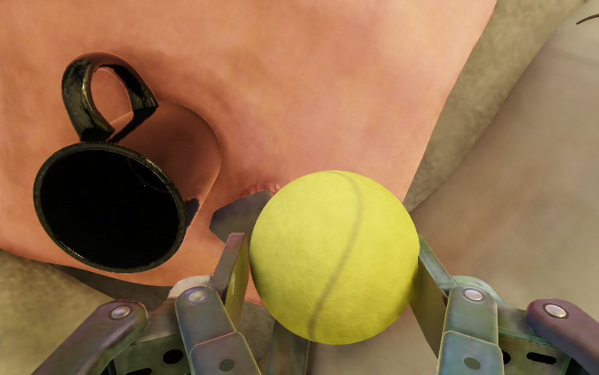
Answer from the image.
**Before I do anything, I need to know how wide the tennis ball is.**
About 5.7 cm

